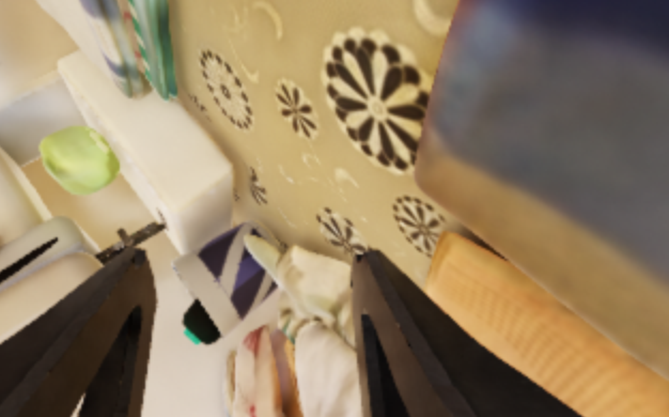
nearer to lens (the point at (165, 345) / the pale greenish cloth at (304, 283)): the pale greenish cloth at (304, 283)
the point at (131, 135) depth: 36.7 centimetres
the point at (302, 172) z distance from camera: 29.7 centimetres
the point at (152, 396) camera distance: 43.5 centimetres
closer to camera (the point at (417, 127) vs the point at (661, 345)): the point at (661, 345)
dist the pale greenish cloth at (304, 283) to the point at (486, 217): 21.7 centimetres
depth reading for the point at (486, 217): 13.9 centimetres
